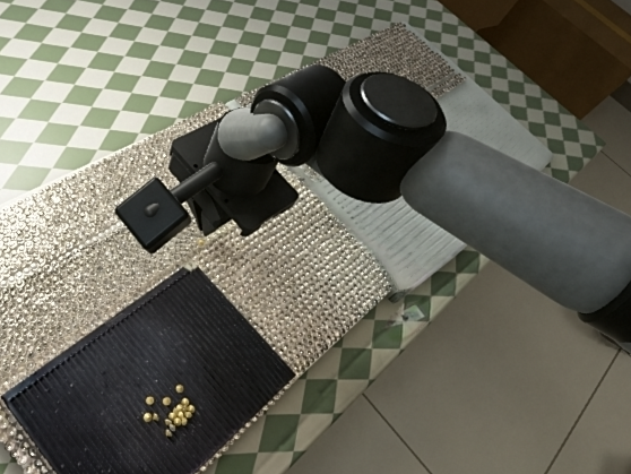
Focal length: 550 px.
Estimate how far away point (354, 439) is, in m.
1.25
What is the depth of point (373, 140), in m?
0.30
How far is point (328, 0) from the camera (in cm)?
91.1
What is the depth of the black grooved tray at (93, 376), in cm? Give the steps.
Actual size ≈ 14.1 cm
Opposite edges: (102, 323), (204, 463)
Size in the image = √((204 − 102)² + (463 − 323)²) = 173 px
Distance = focal length × actual size ÷ size in the image = 550 × 14.1 ÷ 173 = 44.8 cm
